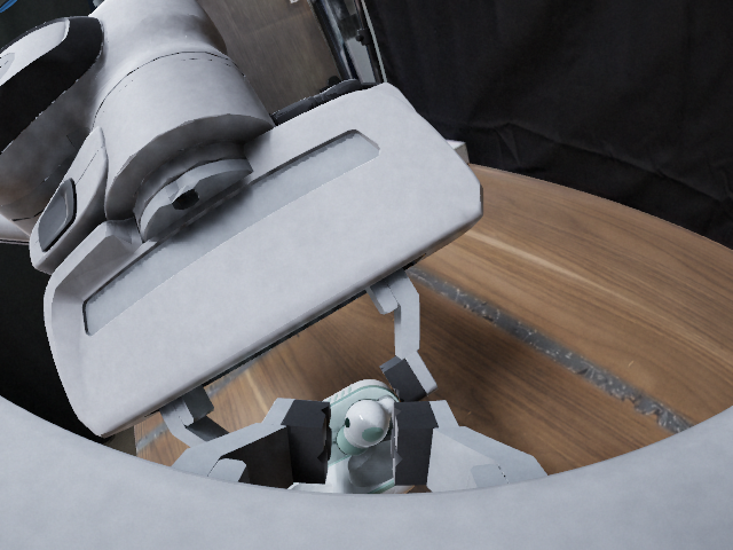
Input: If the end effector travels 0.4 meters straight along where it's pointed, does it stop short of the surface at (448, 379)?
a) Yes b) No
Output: b
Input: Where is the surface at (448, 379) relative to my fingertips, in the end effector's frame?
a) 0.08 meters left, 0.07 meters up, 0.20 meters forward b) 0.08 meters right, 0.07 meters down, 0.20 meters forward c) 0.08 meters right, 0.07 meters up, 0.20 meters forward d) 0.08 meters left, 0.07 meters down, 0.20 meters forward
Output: b
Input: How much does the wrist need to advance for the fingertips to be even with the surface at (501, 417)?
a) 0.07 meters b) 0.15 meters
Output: b
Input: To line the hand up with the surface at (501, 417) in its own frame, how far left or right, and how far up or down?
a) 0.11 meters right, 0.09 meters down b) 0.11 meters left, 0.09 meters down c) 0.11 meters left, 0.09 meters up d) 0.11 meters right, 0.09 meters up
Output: a
